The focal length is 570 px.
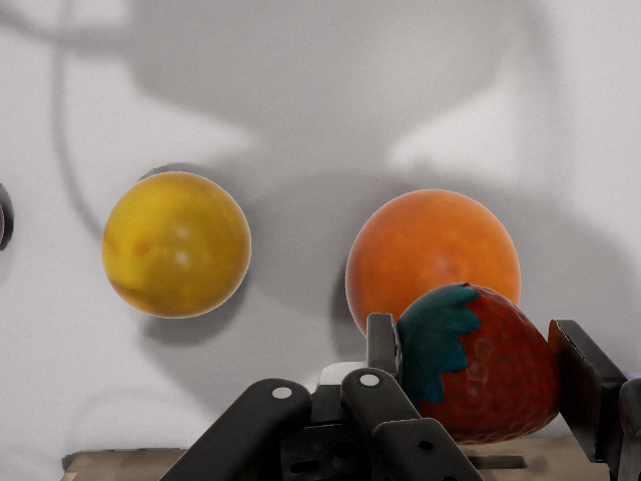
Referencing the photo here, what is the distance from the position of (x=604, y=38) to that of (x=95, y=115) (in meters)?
0.219

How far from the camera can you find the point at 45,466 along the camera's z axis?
308mm

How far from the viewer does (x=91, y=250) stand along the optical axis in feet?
0.887

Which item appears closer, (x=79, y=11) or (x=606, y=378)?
(x=606, y=378)

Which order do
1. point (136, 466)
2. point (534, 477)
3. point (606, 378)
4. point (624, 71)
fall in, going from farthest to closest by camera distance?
1. point (136, 466)
2. point (534, 477)
3. point (624, 71)
4. point (606, 378)

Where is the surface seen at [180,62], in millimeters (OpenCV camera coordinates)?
(-60, -76, 243)

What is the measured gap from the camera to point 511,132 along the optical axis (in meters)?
0.245

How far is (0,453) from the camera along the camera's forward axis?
30.8 centimetres

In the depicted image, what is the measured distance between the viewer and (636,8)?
0.228 m

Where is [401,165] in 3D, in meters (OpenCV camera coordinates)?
(0.036, -0.033, 0.251)

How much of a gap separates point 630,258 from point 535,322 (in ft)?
0.167

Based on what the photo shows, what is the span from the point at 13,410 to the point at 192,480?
257 millimetres

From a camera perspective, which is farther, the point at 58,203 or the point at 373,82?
the point at 58,203

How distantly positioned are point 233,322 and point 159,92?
0.112 meters

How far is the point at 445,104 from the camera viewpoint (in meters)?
0.243

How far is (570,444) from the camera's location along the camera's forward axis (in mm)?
280

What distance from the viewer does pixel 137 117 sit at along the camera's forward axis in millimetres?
251
